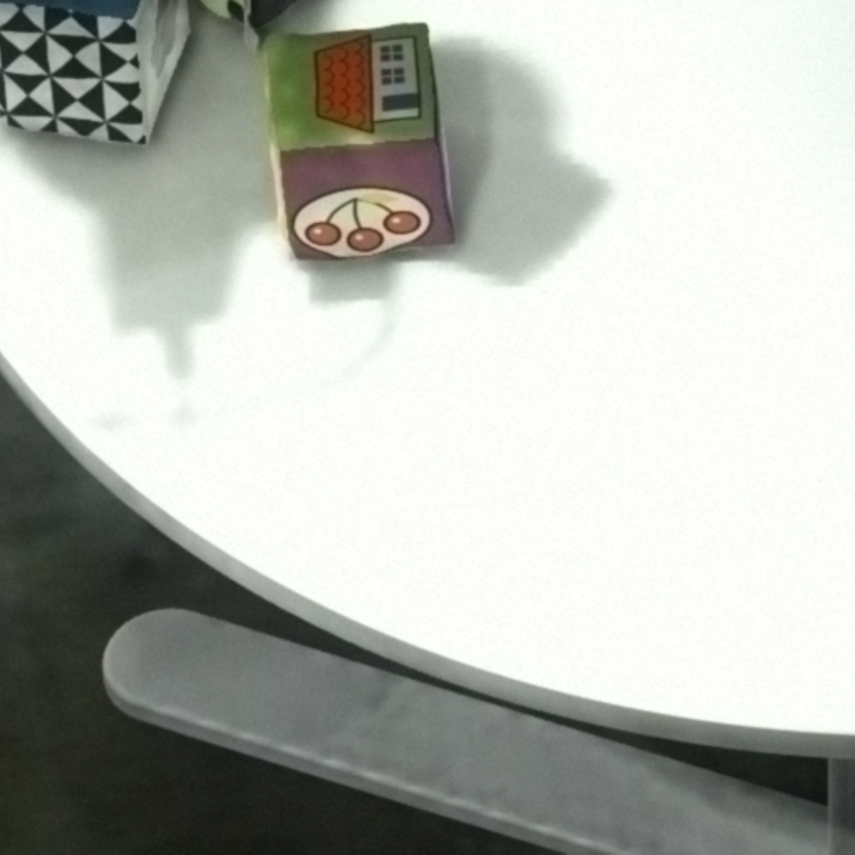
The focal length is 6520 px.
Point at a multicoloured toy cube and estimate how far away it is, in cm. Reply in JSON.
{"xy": [389, 159], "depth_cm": 299.1}
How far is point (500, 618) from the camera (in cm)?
287.7
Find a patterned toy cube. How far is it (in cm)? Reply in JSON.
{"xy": [92, 20], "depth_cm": 304.8}
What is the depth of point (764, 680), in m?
2.847
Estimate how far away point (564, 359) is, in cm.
299.0
